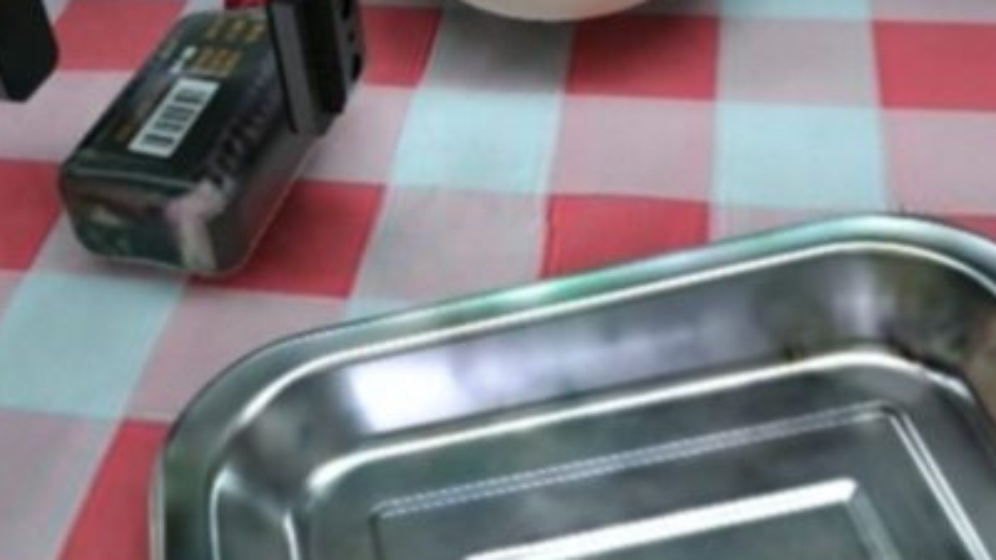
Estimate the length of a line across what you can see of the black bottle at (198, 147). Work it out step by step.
True size: about 5.0 cm
Edge pixels: (122, 87), (276, 209)
Size in the image = sqrt((276 - 122)^2 + (209 - 87)^2) = 196 px
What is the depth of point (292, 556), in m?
0.243
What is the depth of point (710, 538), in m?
0.238
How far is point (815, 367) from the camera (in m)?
0.266
